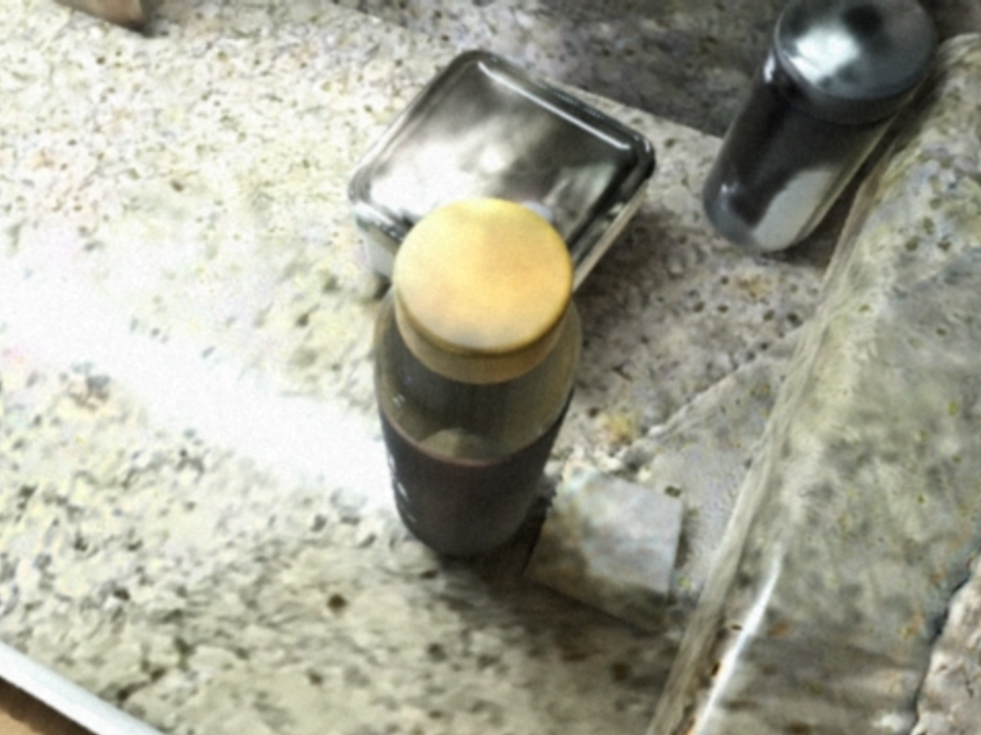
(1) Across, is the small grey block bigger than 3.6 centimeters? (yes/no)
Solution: Yes
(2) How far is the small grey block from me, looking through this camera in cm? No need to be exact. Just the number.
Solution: 44
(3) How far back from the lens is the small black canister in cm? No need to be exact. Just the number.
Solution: 44
